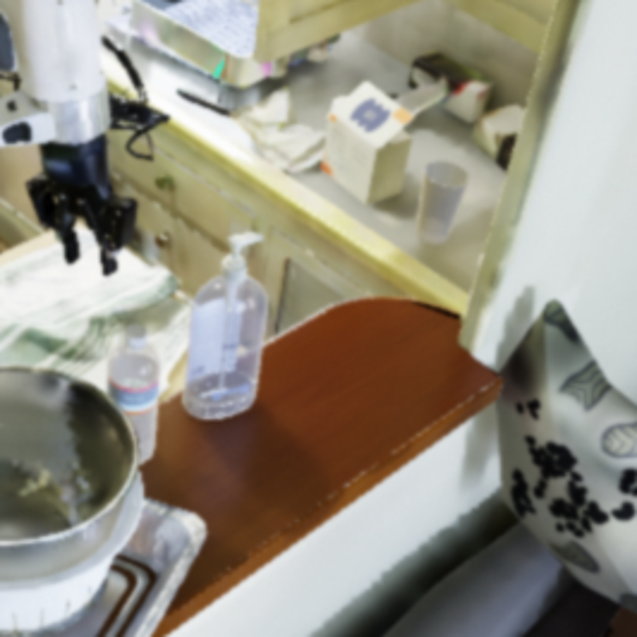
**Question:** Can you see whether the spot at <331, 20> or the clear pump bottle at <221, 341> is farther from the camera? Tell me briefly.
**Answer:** That would be the spot at <331, 20>.

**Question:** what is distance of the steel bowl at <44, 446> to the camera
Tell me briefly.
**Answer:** 1.47 m, roughly.

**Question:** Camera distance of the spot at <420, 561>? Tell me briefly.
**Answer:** About 2.25 m from the camera.

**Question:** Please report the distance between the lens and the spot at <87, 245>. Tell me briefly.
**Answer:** Looks like 2.21 m.

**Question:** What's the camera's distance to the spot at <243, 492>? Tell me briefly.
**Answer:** 1.64 m.

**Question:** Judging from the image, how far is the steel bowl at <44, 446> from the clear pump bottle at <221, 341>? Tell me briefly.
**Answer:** It's about 0.28 m.

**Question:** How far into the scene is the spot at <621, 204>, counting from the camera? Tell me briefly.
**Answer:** It's 2.03 m away.

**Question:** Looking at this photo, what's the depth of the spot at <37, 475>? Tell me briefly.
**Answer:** That's 1.47 m.

